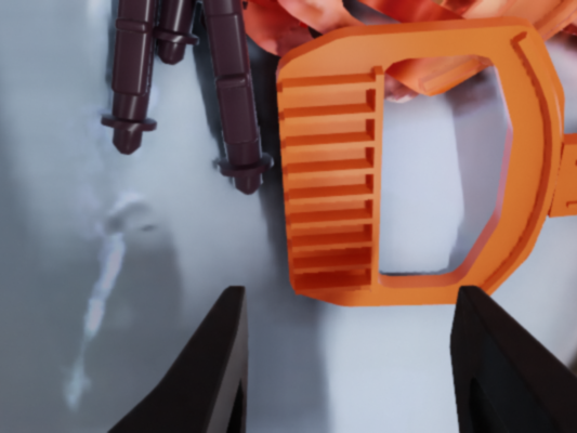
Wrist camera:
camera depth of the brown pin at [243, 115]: 5.9in.
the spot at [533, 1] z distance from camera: 5.4in.
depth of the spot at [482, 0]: 5.5in.
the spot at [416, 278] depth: 6.7in.
